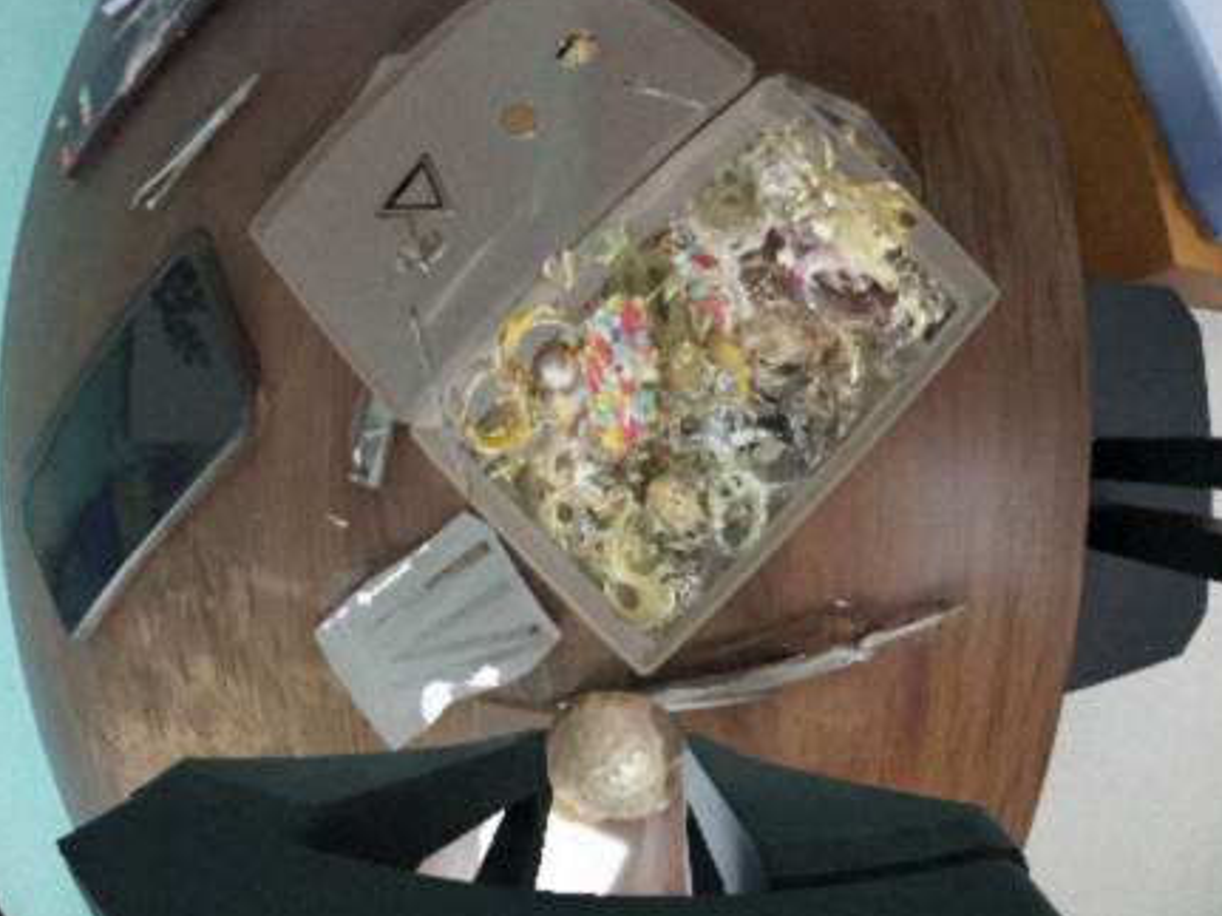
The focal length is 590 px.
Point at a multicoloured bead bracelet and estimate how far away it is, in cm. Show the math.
Position in the image: (613, 432)
Edges: (620, 292), (620, 458)
Size in pixels = 458 - 292 = 166 px
True size ≈ 3.8 cm
Distance from the camera = focal length * true size / size in pixels = 590 * 3.8 / 166 = 13.5 cm
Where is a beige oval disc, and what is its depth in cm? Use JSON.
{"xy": [599, 744], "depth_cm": 9.8}
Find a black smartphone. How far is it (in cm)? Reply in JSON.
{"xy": [120, 469], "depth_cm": 15.4}
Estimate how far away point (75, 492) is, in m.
0.154
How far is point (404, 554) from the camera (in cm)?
16.3
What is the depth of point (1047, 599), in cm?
16.3
